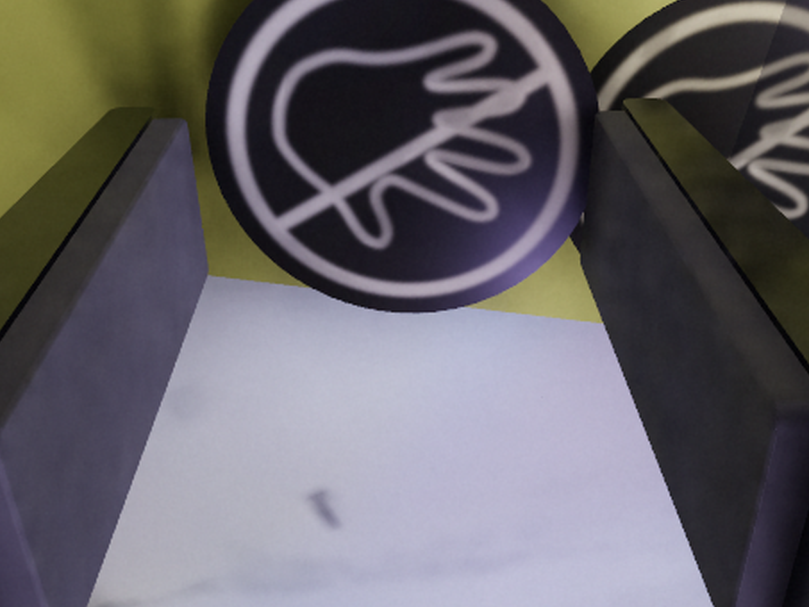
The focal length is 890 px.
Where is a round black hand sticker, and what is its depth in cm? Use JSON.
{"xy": [477, 150], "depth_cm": 8.9}
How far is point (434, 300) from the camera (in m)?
0.099
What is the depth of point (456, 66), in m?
0.085
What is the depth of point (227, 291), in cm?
11.6
